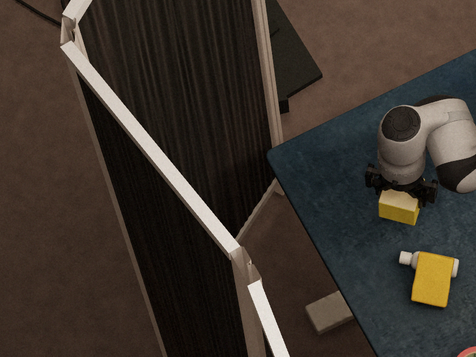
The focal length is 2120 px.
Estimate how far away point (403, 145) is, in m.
3.78
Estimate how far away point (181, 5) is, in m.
3.75
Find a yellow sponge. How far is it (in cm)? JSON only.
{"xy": [431, 277], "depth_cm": 407.1}
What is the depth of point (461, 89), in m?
4.28
